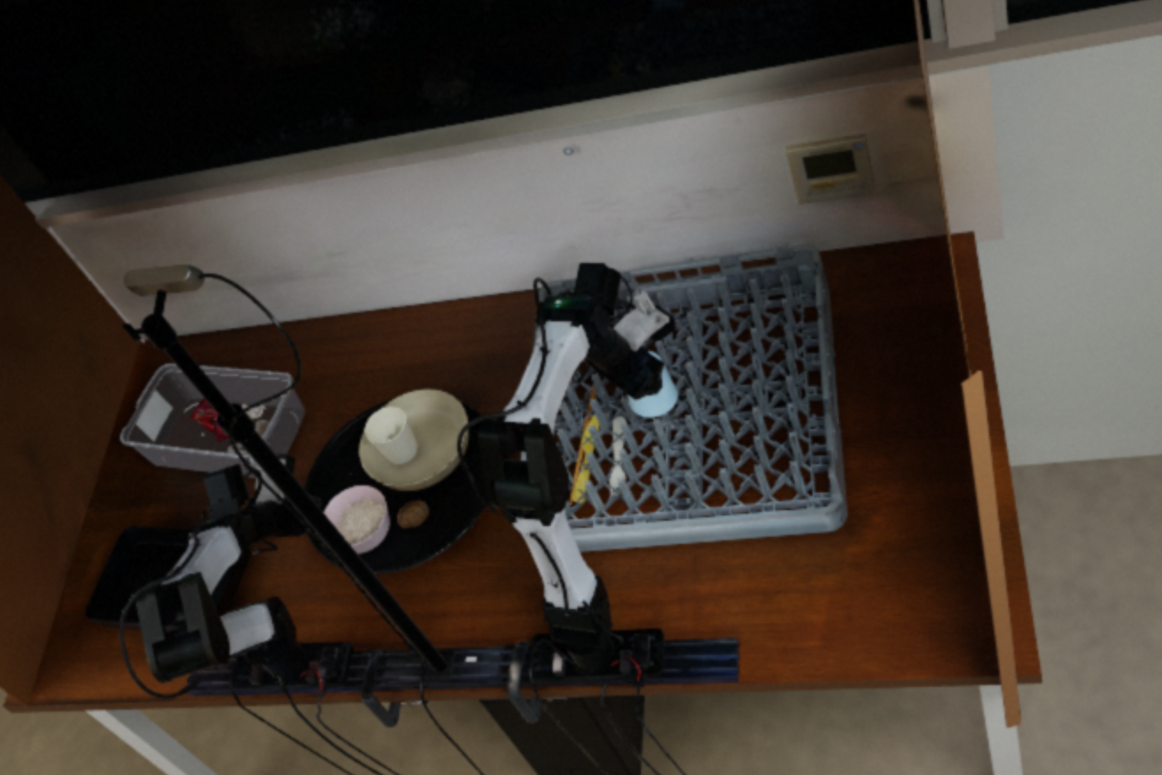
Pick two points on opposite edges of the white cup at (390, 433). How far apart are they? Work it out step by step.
Actual size ≈ 10.2 cm
Edge pixels: (378, 409), (404, 462)
Size in pixels = √((404 − 378)² + (462 − 409)²) = 59 px
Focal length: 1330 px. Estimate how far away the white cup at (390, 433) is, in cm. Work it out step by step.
Distance from the camera = focal length × actual size ÷ size in pixels = 1330 × 10.2 ÷ 59 = 229.9 cm
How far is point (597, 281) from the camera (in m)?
1.870
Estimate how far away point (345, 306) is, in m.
2.634
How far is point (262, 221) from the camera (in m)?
2.471
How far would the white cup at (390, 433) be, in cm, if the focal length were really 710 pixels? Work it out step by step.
Distance from the camera = focal length × actual size ÷ size in pixels = 710 × 10.2 ÷ 59 = 122.7 cm
